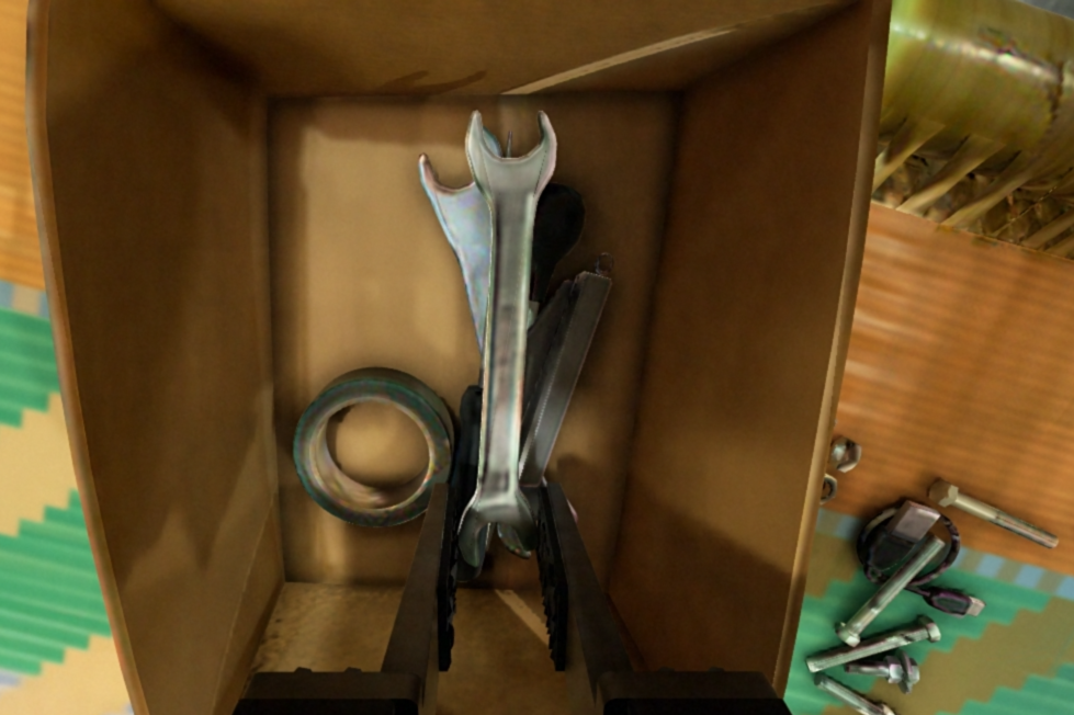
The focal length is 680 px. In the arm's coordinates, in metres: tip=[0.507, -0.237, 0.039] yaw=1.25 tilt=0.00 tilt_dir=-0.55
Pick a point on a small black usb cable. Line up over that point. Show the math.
Small black usb cable: at (873, 540)
Where the gripper would land: (495, 464)
Error right in the image: about 0.145 m
Error up in the image: about -0.037 m
Image right, in the arm's axes = (cos(yaw), sin(yaw)) = (cos(1.25), sin(1.25)) = (0.315, 0.949)
Image up, in the arm's axes = (-sin(yaw), cos(yaw)) = (-0.949, 0.315)
Move = error right * image right + error up * image up = 0.145 * (0.315, 0.949) + (-0.037) * (-0.949, 0.315) = (0.081, 0.126) m
New position = tip + move = (0.507, -0.237) + (0.081, 0.126) = (0.588, -0.111) m
Distance to move = sqrt(0.081^2 + 0.126^2) = 0.150 m
Lined up before moving (within 0.02 m)? 0.150 >= 0.02, so no
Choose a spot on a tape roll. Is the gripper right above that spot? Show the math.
Tape roll: at (430, 416)
Where the gripper would land: (495, 464)
Error right in the image: about -0.020 m
Error up in the image: about 0.023 m
Image right, in the arm's axes = (cos(yaw), sin(yaw)) = (cos(1.25), sin(1.25)) = (0.315, 0.949)
Image up, in the arm's axes = (-sin(yaw), cos(yaw)) = (-0.949, 0.315)
Move = error right * image right + error up * image up = -0.020 * (0.315, 0.949) + 0.023 * (-0.949, 0.315) = (-0.028, -0.012) m
New position = tip + move = (0.507, -0.237) + (-0.028, -0.012) = (0.479, -0.249) m
Distance to move = sqrt((-0.028)^2 + (-0.012)^2) = 0.030 m
Lined up (within 0.02 m)? 0.030 >= 0.02, so no
